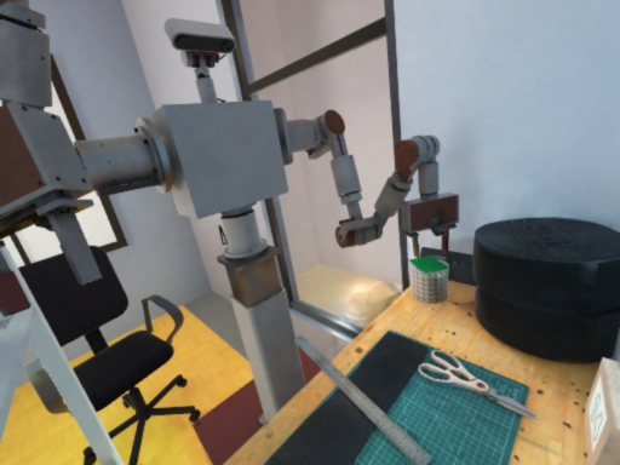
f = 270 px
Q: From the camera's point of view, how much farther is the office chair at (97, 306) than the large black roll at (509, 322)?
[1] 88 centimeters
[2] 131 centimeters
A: 1
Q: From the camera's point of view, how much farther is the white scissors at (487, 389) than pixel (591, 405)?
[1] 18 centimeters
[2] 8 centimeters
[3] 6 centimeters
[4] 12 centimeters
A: 2
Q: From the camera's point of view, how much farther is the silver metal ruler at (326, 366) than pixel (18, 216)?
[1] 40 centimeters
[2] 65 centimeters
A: 1
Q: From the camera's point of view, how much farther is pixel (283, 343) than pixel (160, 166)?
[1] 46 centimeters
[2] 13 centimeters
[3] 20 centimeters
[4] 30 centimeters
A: 4
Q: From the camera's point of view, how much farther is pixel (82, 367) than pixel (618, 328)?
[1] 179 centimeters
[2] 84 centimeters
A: 2
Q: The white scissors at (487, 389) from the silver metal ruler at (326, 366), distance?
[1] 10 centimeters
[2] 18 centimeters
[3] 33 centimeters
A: 3
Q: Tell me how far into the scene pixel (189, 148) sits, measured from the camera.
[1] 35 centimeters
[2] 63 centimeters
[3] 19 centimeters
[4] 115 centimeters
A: 2
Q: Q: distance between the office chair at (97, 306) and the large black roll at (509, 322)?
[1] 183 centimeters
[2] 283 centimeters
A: 1
